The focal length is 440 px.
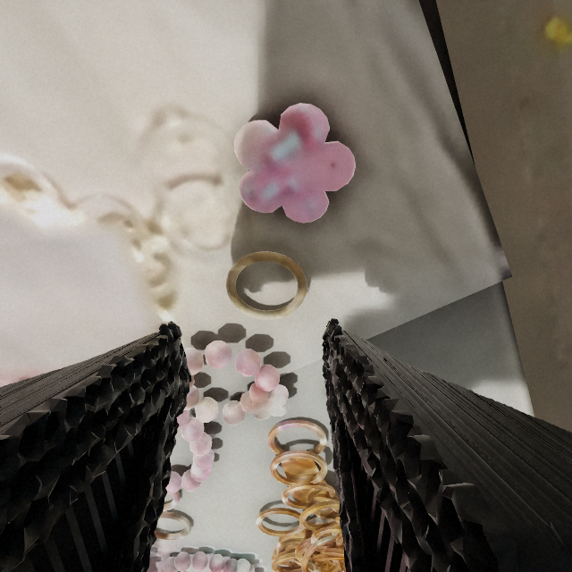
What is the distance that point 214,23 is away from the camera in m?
0.09

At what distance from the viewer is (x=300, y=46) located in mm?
92

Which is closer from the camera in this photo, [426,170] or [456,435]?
[456,435]

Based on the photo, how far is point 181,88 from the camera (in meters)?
0.10

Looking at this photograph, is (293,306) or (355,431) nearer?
(355,431)

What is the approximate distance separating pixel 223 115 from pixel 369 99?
33 mm

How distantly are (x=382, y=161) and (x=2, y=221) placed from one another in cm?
10.0

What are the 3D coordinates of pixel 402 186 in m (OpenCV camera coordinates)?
(0.029, -0.025, 0.110)

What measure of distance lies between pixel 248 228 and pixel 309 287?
0.03 meters

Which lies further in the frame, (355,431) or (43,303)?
(43,303)

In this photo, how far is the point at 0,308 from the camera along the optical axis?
0.436 ft

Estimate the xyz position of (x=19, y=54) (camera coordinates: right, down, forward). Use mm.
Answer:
(-57, -49, 94)

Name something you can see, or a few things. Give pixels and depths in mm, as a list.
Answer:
- large pink flower bead (280,155): 98 mm
- gold ring (245,259): 118 mm

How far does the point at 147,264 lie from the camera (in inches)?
4.85

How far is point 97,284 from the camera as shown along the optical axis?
5.01 inches

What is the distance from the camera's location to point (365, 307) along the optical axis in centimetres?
13.1

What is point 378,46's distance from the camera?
9.3 cm
